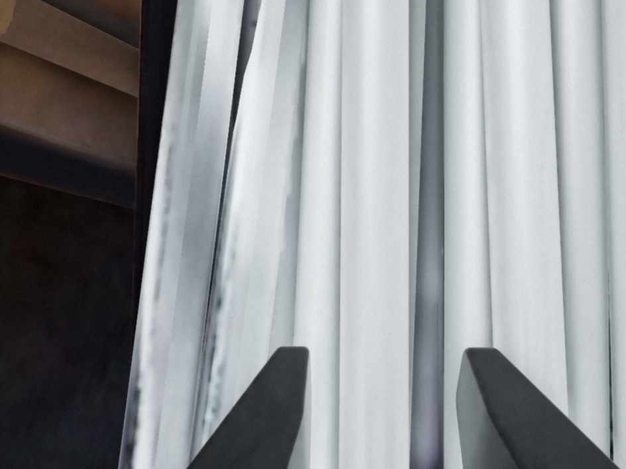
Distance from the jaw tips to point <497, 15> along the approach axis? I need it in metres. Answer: 0.066 m forward.
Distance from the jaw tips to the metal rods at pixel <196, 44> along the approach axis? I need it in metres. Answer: 0.064 m forward.
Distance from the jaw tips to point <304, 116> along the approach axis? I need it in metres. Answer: 0.068 m forward.
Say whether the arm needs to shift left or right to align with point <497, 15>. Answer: Right for point <497, 15>.
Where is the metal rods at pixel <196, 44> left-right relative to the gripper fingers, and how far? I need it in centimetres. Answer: 3.4 cm left, roughly.
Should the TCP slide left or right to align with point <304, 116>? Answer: Left, judging by the image.
